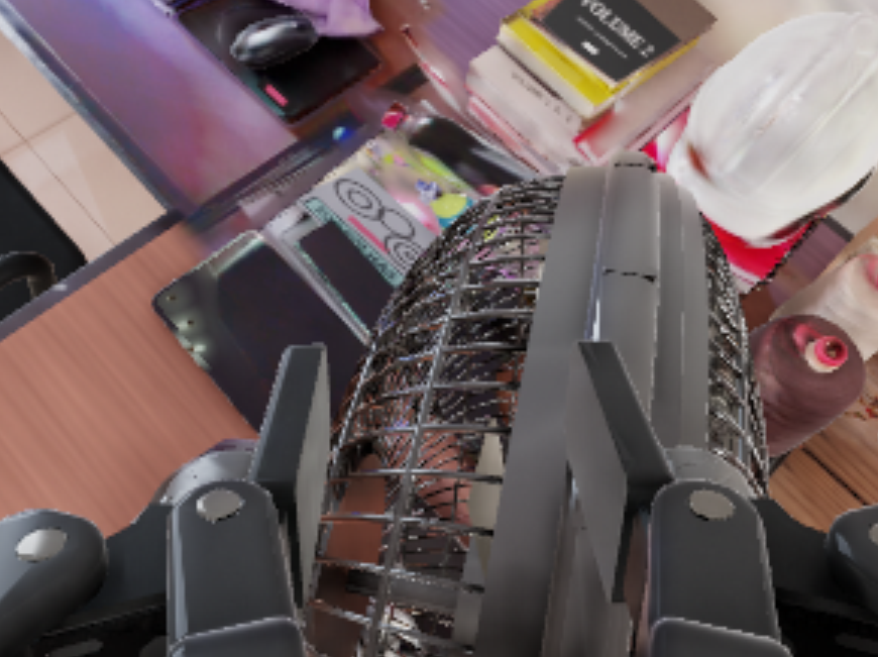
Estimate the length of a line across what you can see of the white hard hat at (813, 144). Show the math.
Actual size ≈ 21.3 cm
Edge pixels: (742, 50), (853, 196)
Size in the image = √((853 - 742)² + (196 - 50)²) = 183 px
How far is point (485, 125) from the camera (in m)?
1.121
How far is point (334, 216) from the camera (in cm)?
101.2
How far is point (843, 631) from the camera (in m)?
0.086
